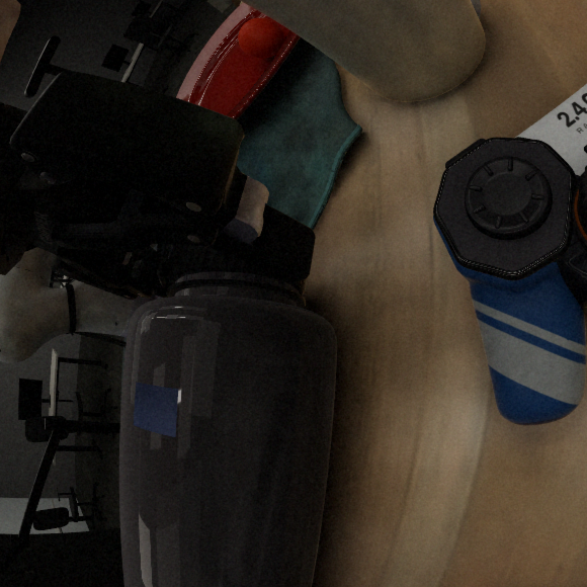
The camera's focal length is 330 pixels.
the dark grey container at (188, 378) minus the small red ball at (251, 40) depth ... -4.9 inches
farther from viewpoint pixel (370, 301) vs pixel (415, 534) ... pixel (370, 301)
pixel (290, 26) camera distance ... 4.5 inches
